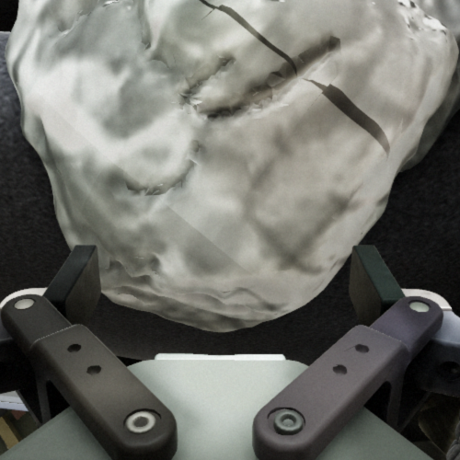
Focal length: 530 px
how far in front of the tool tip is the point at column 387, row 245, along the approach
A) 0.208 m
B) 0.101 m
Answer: B) 0.101 m
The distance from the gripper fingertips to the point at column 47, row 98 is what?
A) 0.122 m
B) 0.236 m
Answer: A) 0.122 m
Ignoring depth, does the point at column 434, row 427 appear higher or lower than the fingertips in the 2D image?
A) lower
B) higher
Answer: A) lower
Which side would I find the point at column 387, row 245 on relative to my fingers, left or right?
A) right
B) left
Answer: A) right
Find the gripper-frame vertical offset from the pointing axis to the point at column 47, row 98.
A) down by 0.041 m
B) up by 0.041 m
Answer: B) up by 0.041 m
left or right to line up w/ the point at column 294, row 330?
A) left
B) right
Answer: B) right
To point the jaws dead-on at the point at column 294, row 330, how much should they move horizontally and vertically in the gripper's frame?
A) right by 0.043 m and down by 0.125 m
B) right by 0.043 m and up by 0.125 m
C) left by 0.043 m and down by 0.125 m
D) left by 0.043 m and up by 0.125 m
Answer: A) right by 0.043 m and down by 0.125 m
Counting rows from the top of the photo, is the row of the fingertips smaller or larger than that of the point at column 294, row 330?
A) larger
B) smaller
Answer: B) smaller
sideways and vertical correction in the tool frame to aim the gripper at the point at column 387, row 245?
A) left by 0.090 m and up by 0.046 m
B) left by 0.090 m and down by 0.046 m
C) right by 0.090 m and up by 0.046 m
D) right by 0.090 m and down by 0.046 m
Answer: D) right by 0.090 m and down by 0.046 m
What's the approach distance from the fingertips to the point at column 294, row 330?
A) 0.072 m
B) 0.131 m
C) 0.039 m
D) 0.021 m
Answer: B) 0.131 m
